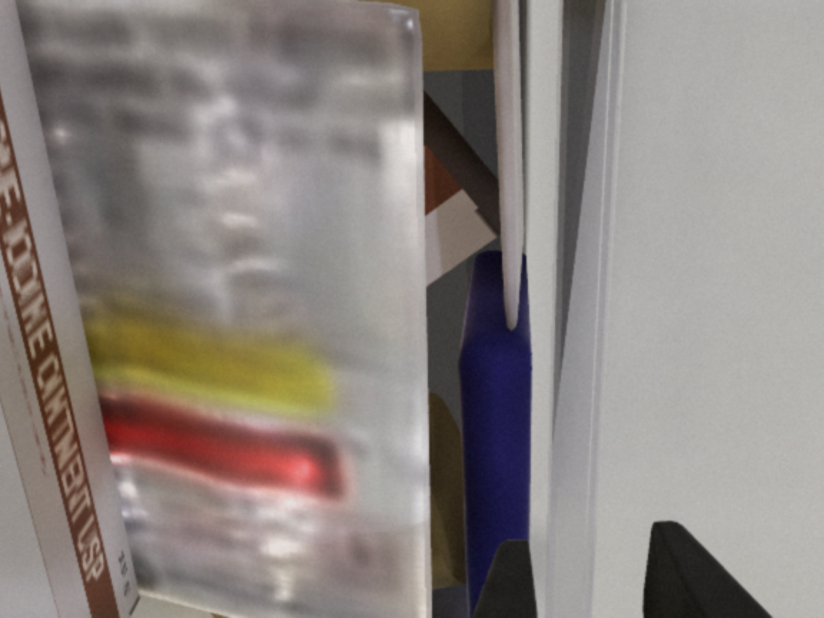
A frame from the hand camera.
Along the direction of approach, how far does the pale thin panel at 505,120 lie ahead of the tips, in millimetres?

42 millimetres

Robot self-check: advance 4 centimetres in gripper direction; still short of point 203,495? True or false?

False

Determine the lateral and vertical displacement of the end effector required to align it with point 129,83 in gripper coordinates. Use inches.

2.1 inches left, 2.0 inches up

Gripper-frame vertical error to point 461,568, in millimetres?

46 millimetres down

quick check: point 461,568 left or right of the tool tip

Left

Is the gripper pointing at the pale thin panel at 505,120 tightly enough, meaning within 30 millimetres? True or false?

False

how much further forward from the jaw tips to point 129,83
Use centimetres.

2.4 centimetres

